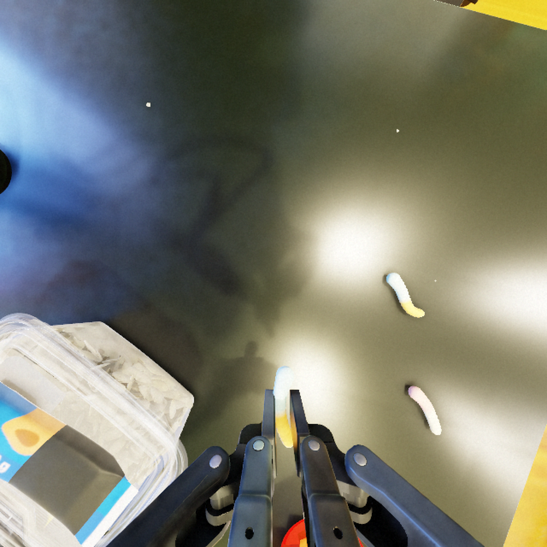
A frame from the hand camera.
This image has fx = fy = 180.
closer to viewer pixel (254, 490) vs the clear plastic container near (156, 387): Pixel (254, 490)
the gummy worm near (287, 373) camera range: 118 millimetres
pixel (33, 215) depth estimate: 196 millimetres
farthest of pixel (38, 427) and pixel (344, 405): Pixel (344, 405)
